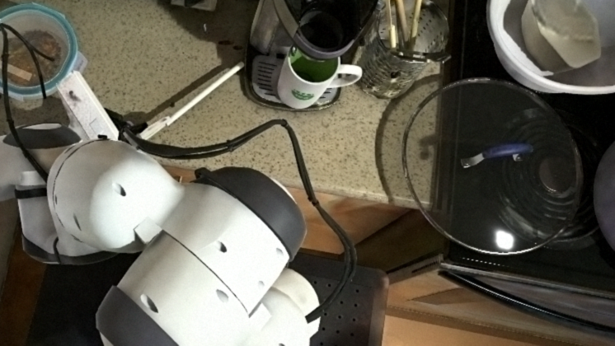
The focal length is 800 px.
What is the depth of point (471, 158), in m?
1.309
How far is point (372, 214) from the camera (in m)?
1.619
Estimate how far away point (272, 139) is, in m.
1.406
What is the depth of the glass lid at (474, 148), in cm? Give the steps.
Actual size ≈ 30.6 cm
Edge pixels: (424, 98), (560, 234)
Apparent size = √((560 - 424)² + (234 - 98)²) = 192 px
Depth = focal length · actual size / apparent size = 800 · 30.6 / 192 = 127.5 cm
